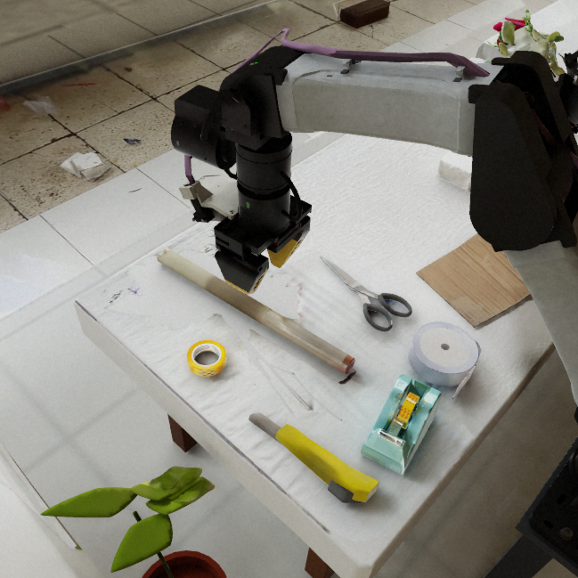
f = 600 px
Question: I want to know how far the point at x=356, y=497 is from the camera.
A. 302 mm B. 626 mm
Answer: B.

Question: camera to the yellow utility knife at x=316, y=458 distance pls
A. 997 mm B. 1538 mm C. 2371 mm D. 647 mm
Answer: D.

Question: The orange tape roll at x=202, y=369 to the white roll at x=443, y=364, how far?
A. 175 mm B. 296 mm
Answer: B.

